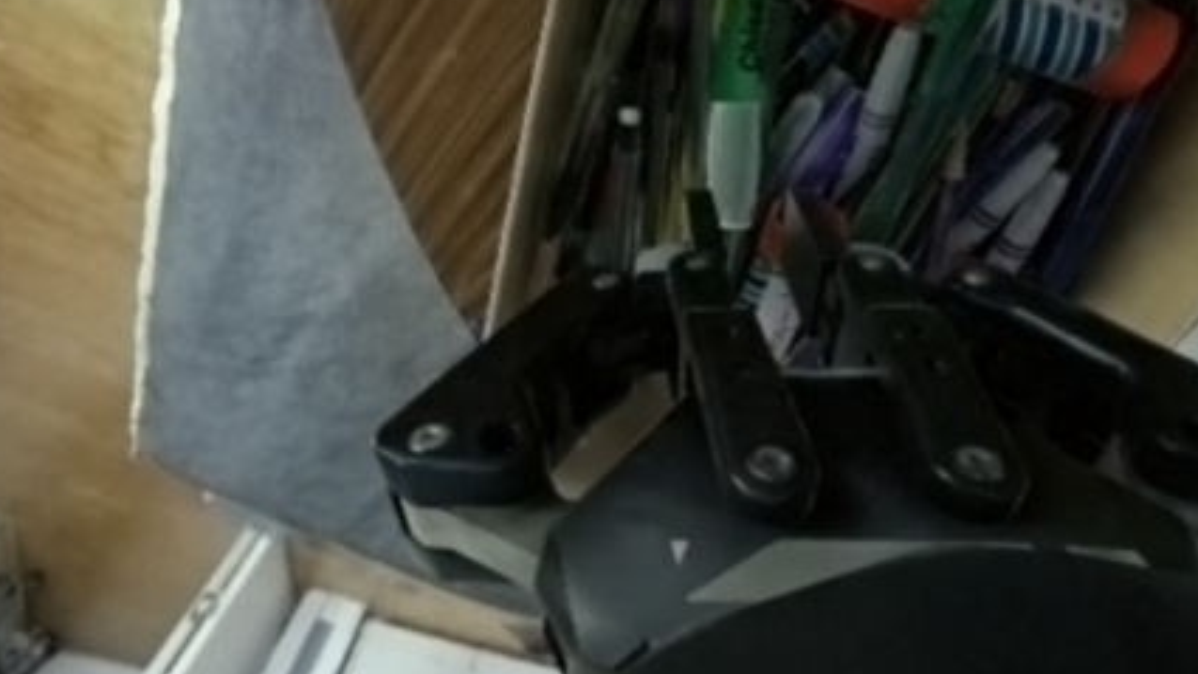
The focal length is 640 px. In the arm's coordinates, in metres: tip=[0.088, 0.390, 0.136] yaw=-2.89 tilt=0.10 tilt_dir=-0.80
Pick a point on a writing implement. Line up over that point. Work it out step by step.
Writing implement: at (694, 164)
Going straight down, the gripper lands at: (731, 172)
Gap right in the image ≈ -0.011 m
Gap up in the image ≈ 0.001 m
Image right, in the arm's axes = (cos(yaw), sin(yaw)) = (cos(-2.89), sin(-2.89)) = (-0.969, -0.249)
Image up, in the arm's axes = (-sin(yaw), cos(yaw)) = (0.249, -0.969)
Move = gap right × image right + gap up × image up = -0.011 × (-0.969, -0.249) + 0.001 × (0.249, -0.969) = (0.011, 0.002) m
Target = tip + move = (0.088, 0.390) + (0.011, 0.002) = (0.099, 0.392) m
Distance to move = √(0.011² + 0.002²) = 0.011 m
Lined up to begin with (within 0.02 m)? 0.011 < 0.02, so yes
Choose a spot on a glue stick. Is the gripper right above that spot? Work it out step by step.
Glue stick: at (1097, 21)
Going straight down, the gripper lands at: (731, 172)
Gap right in the image ≈ 0.101 m
Gap up in the image ≈ 0.044 m
Image right, in the arm's axes = (cos(yaw), sin(yaw)) = (cos(-2.89), sin(-2.89)) = (-0.969, -0.249)
Image up, in the arm's axes = (-sin(yaw), cos(yaw)) = (0.249, -0.969)
Move = gap right × image right + gap up × image up = 0.101 × (-0.969, -0.249) + 0.044 × (0.249, -0.969) = (-0.087, -0.068) m
Target = tip + move = (0.088, 0.390) + (-0.087, -0.068) = (0.001, 0.322) m
Distance to move = √((-0.087)² + (-0.068)²) = 0.110 m
Lined up (within 0.02 m)? 0.110 ≥ 0.02, so no
